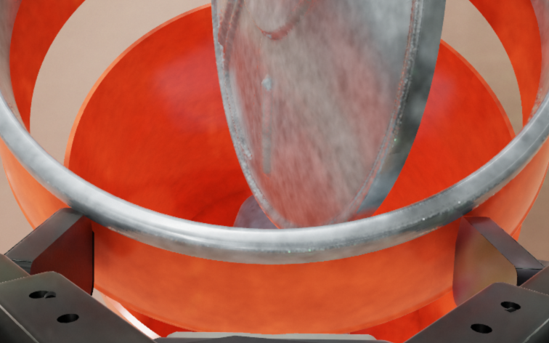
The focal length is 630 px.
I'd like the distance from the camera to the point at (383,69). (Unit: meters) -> 0.126 m
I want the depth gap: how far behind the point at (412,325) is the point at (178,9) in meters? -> 0.150 m
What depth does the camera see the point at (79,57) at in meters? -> 0.500 m
